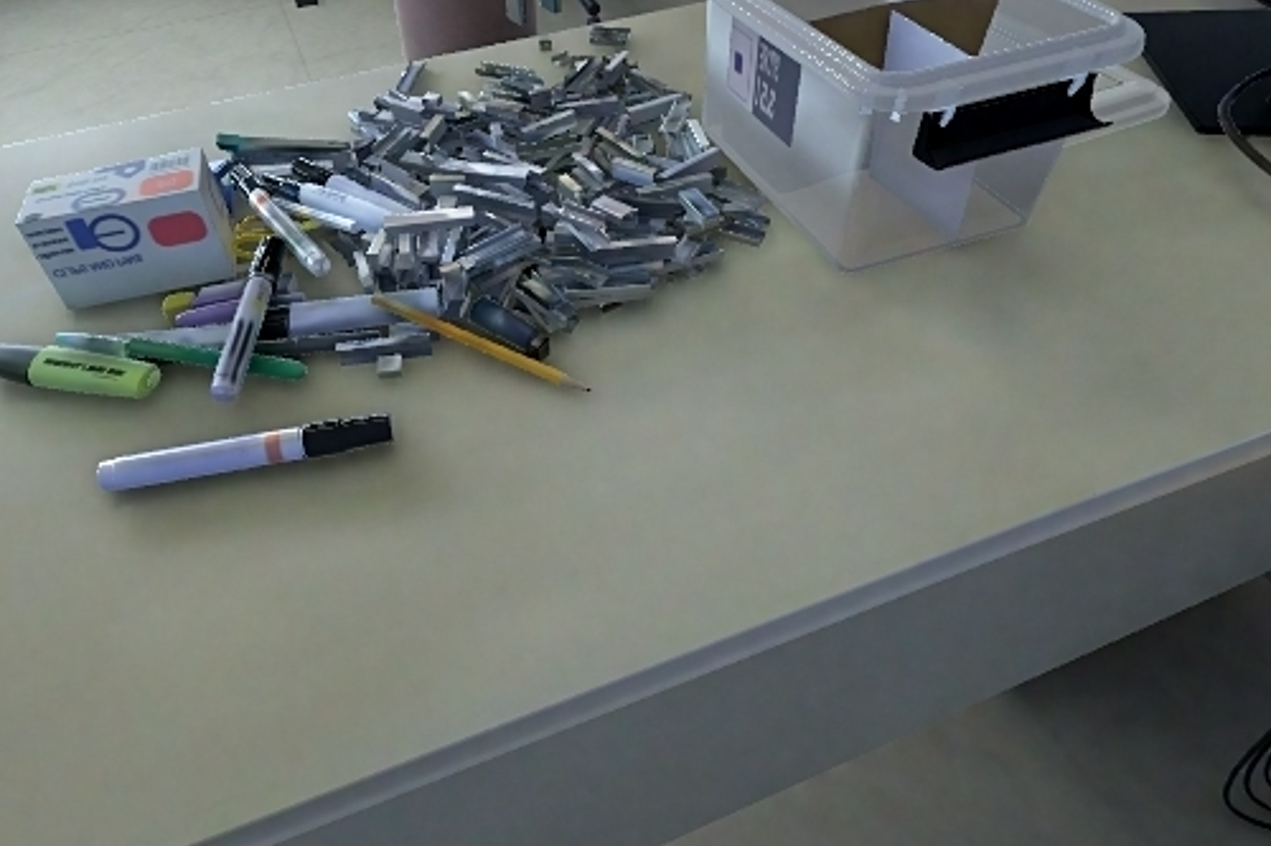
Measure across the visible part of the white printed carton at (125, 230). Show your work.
Actual span ≈ 8.2 cm
Endpoints: (112, 165), (139, 294)
Apparent span = √((139 − 112)² + (294 − 165)²) = 132 px
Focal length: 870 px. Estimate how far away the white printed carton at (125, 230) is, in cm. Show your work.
Distance from the camera = focal length × actual span / apparent span = 870 × 8.2 / 132 = 54.0 cm
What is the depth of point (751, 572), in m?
0.39
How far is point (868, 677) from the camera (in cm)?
60.6
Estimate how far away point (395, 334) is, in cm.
50.8
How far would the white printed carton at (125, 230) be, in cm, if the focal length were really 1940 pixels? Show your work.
Distance from the camera = focal length × actual span / apparent span = 1940 × 8.2 / 132 = 120.5 cm
